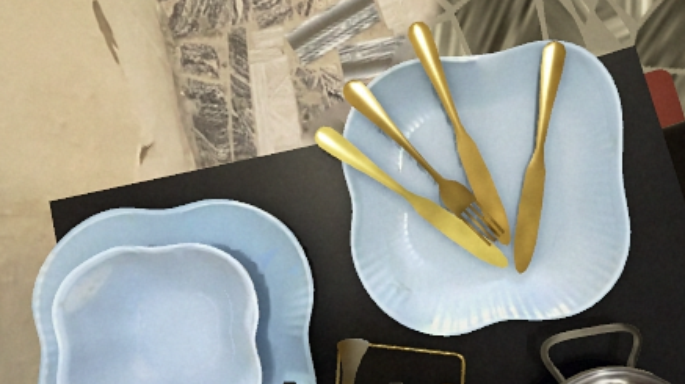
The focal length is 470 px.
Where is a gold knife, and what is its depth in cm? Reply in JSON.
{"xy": [436, 72], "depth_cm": 42.2}
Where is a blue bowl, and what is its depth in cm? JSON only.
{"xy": [157, 345], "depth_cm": 43.3}
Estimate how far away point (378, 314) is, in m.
0.44
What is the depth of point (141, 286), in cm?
42.8
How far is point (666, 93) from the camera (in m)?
1.17
